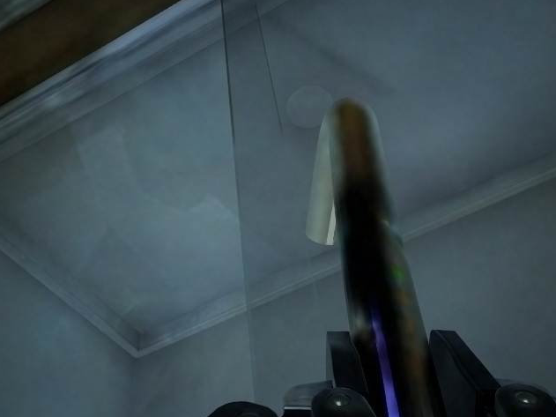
The spot at pixel <366, 270> lies at roughly 17 centimetres from the camera.
Between the spot at pixel <43, 62> and the spot at pixel <384, 182>, the object deeper in the scene is the spot at pixel <43, 62>.
The depth of the spot at pixel <359, 253> exceeds that of the spot at pixel <461, 402> by 4 centimetres.
From the lens, the spot at pixel <364, 316> is about 16 centimetres away.
